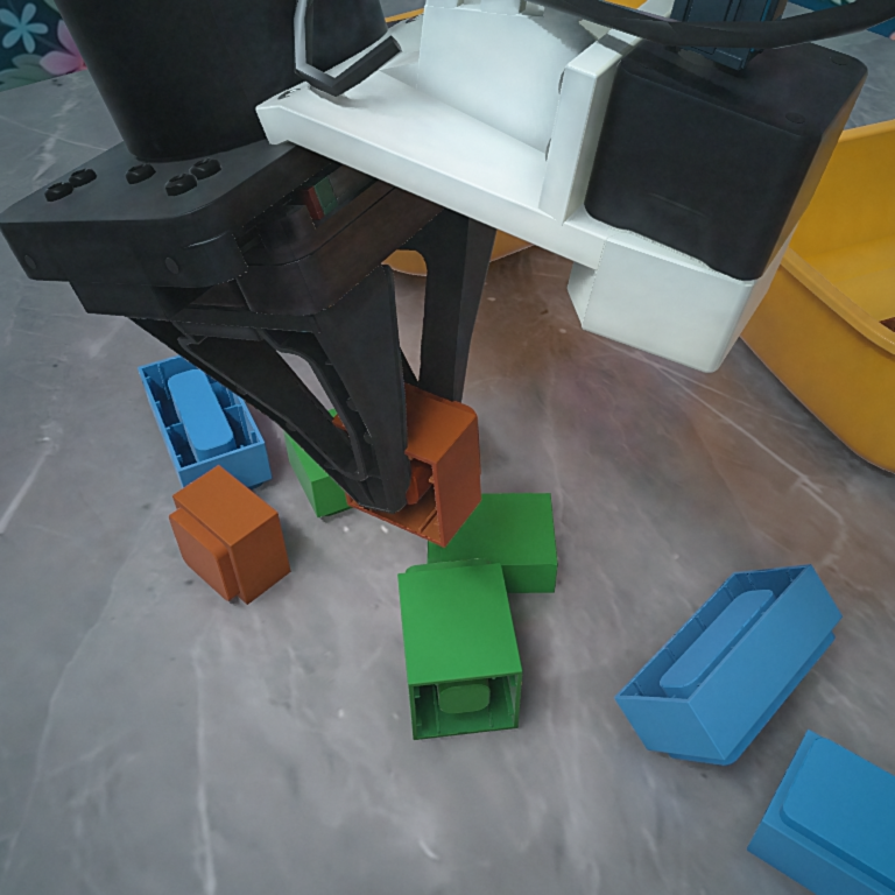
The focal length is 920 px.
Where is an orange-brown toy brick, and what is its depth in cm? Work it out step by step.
Location: (230, 561)
Edges: (190, 483), (270, 588)
Span in the image = sqrt((270 - 190)^2 + (588 - 483)^2) = 132 px
Actual span ≈ 4.4 cm
Distance = focal length * actual span / span in the image = 920 * 4.4 / 132 = 30.7 cm
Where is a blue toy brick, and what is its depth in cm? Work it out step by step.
Location: (754, 666)
Edges: (654, 750), (819, 578)
Span in the image = sqrt((819 - 654)^2 + (750 - 578)^2) = 238 px
Actual span ≈ 7.0 cm
Distance = focal length * actual span / span in the image = 920 * 7.0 / 238 = 27.1 cm
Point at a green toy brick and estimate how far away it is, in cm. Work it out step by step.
Location: (452, 647)
Edges: (453, 560), (470, 734)
Span in the image = sqrt((470 - 453)^2 + (734 - 560)^2) = 175 px
Actual span ≈ 5.2 cm
Distance = focal length * actual span / span in the image = 920 * 5.2 / 175 = 27.3 cm
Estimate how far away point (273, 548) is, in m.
0.307
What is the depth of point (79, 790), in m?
0.267
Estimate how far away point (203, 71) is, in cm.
16.2
